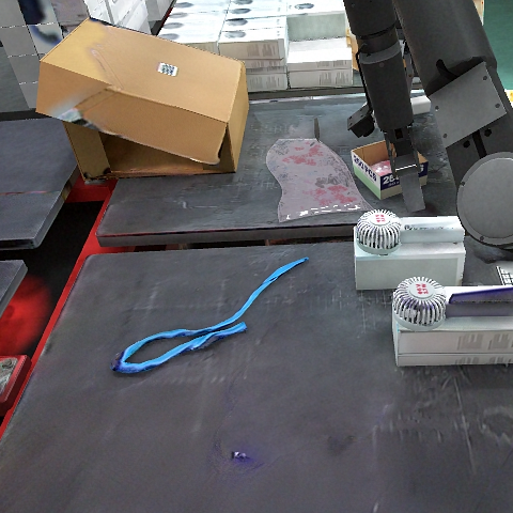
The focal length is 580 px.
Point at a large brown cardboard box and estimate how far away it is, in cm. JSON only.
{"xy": [189, 113], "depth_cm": 98.3}
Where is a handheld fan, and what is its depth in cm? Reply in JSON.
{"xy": [506, 297], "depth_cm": 64.9}
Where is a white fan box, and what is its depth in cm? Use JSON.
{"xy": [456, 346], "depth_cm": 67.1}
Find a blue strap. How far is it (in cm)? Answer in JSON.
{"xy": [212, 338], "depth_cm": 74.6}
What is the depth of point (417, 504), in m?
0.569
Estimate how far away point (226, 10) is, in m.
1.403
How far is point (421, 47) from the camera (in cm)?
46.4
